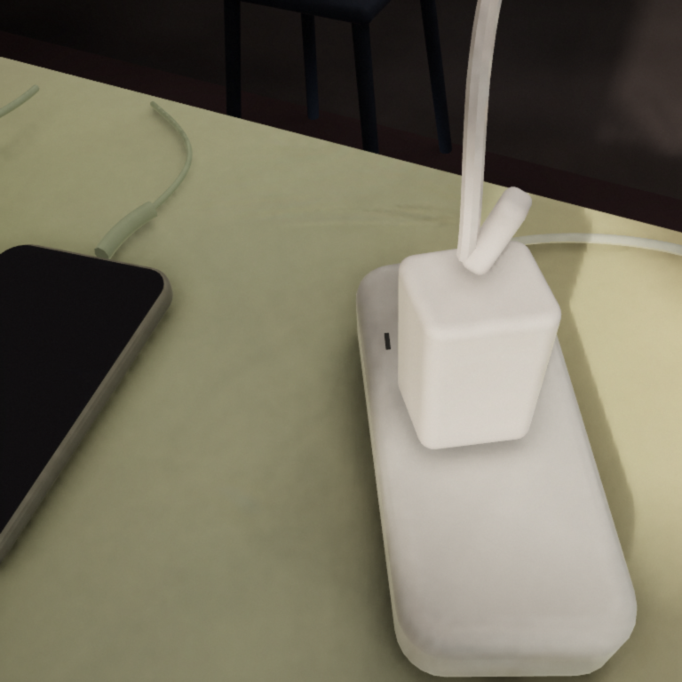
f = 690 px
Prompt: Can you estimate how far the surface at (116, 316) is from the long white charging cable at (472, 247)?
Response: roughly 140 millimetres

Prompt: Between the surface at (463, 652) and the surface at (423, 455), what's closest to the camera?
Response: the surface at (463, 652)

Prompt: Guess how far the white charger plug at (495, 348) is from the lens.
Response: roughly 140 millimetres

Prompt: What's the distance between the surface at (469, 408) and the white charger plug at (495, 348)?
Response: roughly 22 millimetres

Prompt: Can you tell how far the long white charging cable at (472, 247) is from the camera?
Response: roughly 137 millimetres

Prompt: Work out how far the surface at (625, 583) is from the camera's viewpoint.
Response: roughly 150 millimetres

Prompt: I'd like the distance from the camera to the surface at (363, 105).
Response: roughly 1147 millimetres

